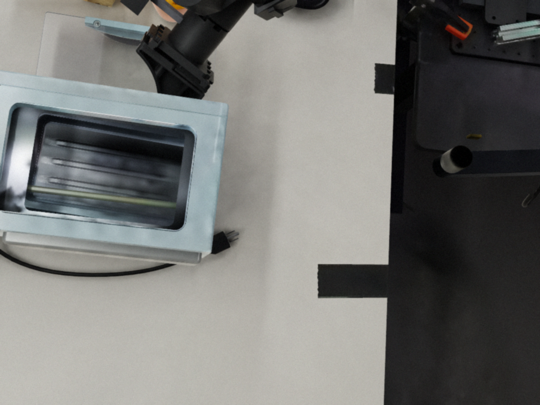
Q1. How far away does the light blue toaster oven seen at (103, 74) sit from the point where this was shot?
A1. Around 89.8 cm

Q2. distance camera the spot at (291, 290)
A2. Around 95.0 cm

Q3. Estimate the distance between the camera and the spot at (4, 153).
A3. Around 72.2 cm

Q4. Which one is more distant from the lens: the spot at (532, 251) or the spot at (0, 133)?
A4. The spot at (532, 251)

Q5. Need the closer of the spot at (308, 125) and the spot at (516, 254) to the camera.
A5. The spot at (308, 125)

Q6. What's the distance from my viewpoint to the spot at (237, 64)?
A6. Around 97.8 cm

